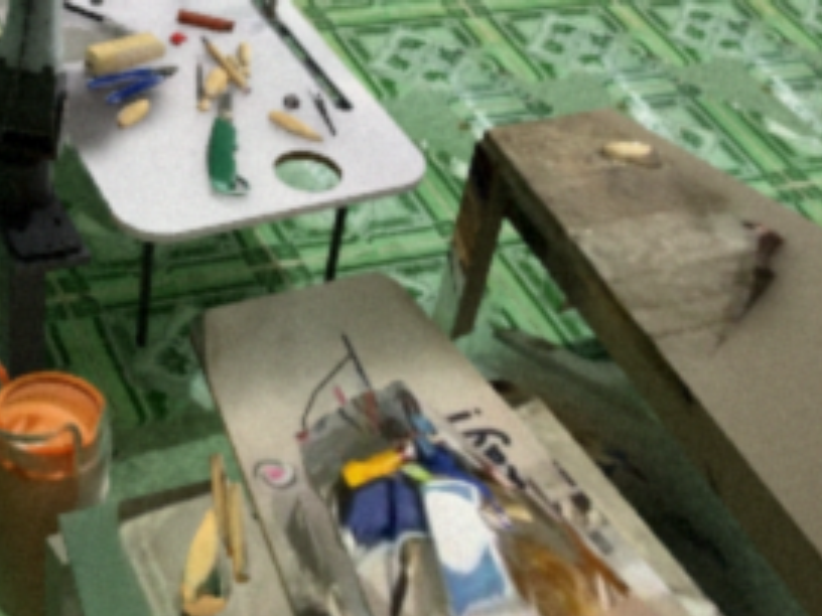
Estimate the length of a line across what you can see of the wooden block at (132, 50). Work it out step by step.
Real size: about 10.1 cm
Edge pixels: (84, 63), (162, 43)
Size in the image = sqrt((162 - 84)^2 + (63 - 43)^2) = 81 px
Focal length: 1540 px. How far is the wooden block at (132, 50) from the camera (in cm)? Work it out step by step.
Distance = focal length * real size / size in the image = 1540 * 10.1 / 81 = 192.0 cm
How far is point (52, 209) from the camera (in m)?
1.635
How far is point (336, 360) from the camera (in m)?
1.598
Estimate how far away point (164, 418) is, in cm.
181.9
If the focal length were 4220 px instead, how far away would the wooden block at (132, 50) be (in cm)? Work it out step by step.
Distance = focal length * real size / size in the image = 4220 * 10.1 / 81 = 526.2 cm
